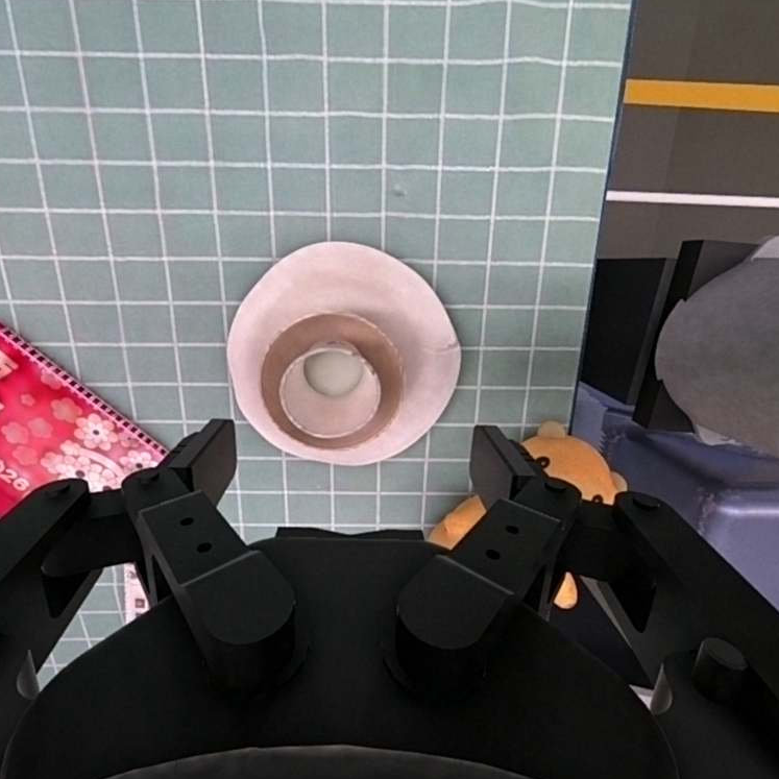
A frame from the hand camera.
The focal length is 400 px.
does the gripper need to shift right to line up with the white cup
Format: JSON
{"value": false}

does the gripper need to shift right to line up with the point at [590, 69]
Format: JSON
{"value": true}

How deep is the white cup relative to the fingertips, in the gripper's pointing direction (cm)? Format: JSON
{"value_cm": 20.1}

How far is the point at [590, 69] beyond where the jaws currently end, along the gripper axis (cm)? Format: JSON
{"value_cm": 23.5}

